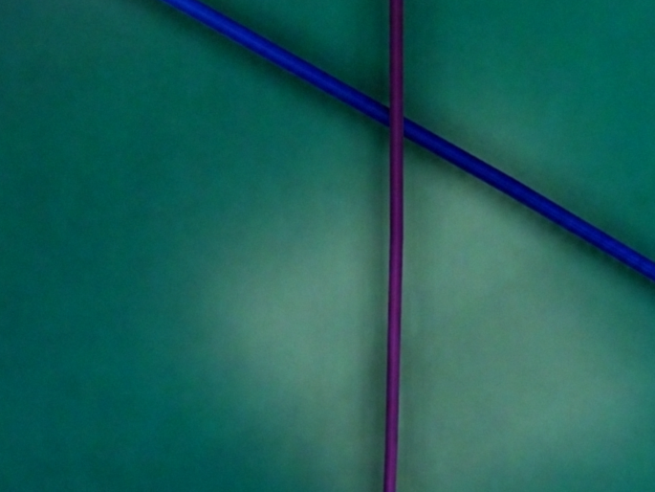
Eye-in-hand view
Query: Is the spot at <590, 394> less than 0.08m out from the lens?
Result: No
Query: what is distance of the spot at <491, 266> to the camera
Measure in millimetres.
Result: About 110mm
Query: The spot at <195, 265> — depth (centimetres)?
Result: About 11.1cm
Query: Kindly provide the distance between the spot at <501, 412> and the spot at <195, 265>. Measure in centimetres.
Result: About 2.7cm
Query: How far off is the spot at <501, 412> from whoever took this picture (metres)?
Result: About 0.114m
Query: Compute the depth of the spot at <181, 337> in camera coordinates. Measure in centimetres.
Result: About 11.3cm
